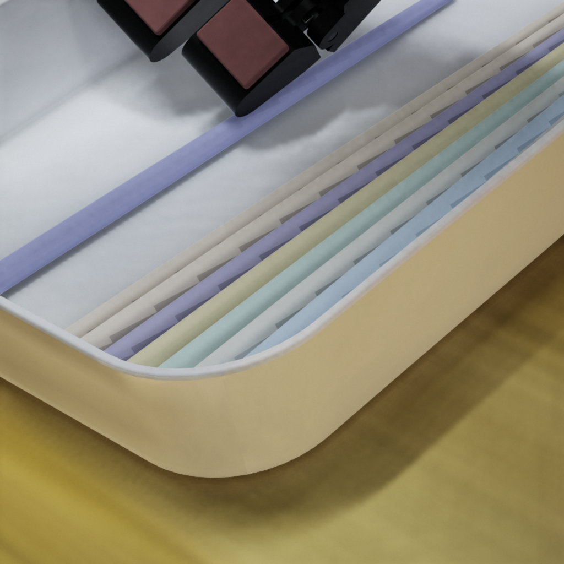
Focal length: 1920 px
- distance from camera to the periwinkle chopstick near (219, 139) in inches? Number only.
= 22.5
- Say the depth of the spot at (199, 538). Give it in inches. Number only.
= 17.7
- For this image, determine the depth of the spot at (81, 334). Give it in inches. Number only.
= 19.9
- Find the distance between the spot at (445, 319) and the camera. Give it in inches. Number only.
= 19.1
